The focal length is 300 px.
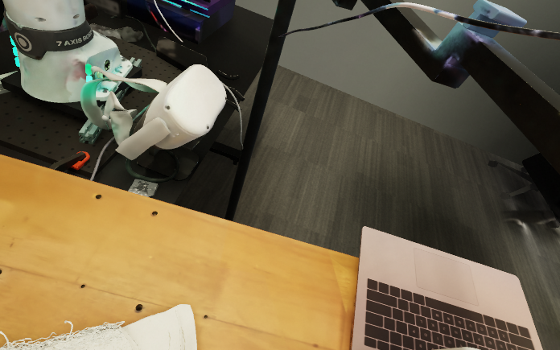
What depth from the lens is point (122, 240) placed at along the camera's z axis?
1.347 feet

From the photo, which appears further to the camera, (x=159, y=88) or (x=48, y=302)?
(x=159, y=88)

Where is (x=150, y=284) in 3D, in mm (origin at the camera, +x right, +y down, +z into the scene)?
(-162, 136, 384)

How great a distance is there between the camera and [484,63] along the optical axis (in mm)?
231

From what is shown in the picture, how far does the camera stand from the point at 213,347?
14.05 inches

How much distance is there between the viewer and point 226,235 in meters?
0.456

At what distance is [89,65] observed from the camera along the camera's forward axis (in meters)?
0.589

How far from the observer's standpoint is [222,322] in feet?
1.238

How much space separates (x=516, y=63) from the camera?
22.3cm

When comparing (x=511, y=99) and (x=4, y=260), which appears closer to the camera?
(x=511, y=99)

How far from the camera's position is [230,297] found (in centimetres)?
39.9

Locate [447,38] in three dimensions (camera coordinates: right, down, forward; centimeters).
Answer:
(14.8, -12.0, 26.2)

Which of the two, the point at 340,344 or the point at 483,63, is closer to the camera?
the point at 483,63

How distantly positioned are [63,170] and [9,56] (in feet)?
1.387

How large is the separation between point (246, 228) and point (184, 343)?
174mm

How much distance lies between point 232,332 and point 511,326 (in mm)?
435

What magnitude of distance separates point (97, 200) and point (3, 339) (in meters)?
0.179
